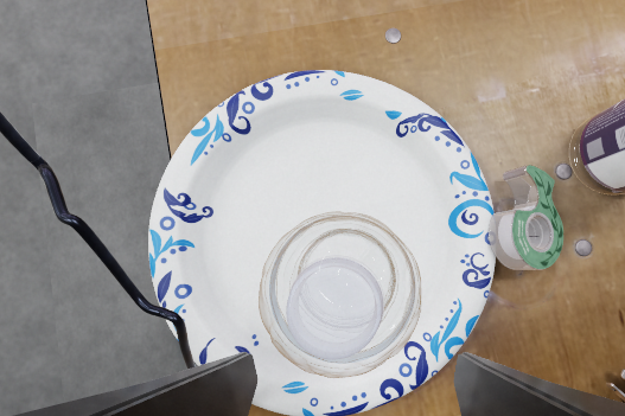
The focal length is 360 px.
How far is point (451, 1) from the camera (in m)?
0.31
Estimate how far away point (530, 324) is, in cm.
28.5
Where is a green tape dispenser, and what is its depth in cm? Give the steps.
Location: (518, 241)
Edges: (525, 164), (525, 270)
Apparent size = 270 - 164 = 106 px
Physical size ≈ 7.5 cm
Depth = focal length × physical size / apparent size = 360 × 7.5 / 106 = 25.5 cm
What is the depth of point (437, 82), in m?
0.30
